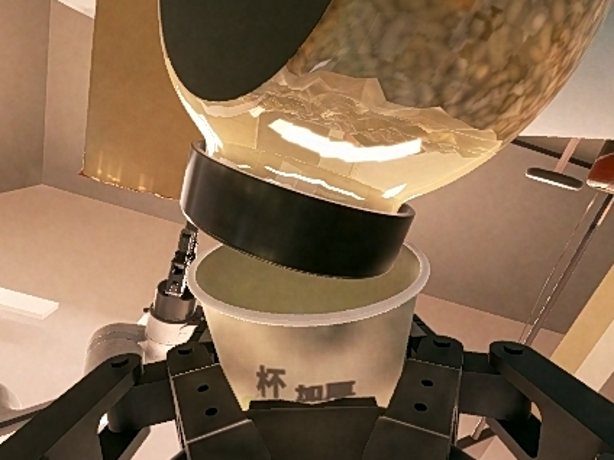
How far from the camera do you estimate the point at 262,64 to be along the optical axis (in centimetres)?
5.7

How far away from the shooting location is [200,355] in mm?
100

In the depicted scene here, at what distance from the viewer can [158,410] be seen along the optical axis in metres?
0.10

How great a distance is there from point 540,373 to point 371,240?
2.29 inches

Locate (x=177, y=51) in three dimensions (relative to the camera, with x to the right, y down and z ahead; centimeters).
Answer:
(-2.9, -3.9, 7.5)

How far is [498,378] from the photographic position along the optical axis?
0.10 meters

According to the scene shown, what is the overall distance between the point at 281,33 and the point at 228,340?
70 millimetres

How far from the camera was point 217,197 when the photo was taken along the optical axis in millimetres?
73

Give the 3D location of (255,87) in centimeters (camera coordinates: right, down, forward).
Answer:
(-0.9, -2.4, 5.8)

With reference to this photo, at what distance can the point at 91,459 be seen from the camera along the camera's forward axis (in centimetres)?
7.6

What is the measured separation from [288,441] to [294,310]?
80 mm

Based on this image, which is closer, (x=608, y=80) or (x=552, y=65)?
(x=552, y=65)

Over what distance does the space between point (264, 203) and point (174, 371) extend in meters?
0.06

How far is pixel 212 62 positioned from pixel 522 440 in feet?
0.39

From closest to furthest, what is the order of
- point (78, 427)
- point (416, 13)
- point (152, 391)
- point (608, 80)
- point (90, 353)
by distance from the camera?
point (416, 13)
point (78, 427)
point (152, 391)
point (608, 80)
point (90, 353)

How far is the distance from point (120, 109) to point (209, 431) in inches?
10.57

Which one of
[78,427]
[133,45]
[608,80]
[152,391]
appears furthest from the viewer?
[133,45]

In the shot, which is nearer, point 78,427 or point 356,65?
point 356,65

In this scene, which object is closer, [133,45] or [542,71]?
[542,71]

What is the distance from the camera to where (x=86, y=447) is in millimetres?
74

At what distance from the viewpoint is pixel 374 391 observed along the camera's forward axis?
91 mm

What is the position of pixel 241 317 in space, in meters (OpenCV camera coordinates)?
(-0.015, 0.020, 0.076)

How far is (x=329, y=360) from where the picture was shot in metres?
0.08
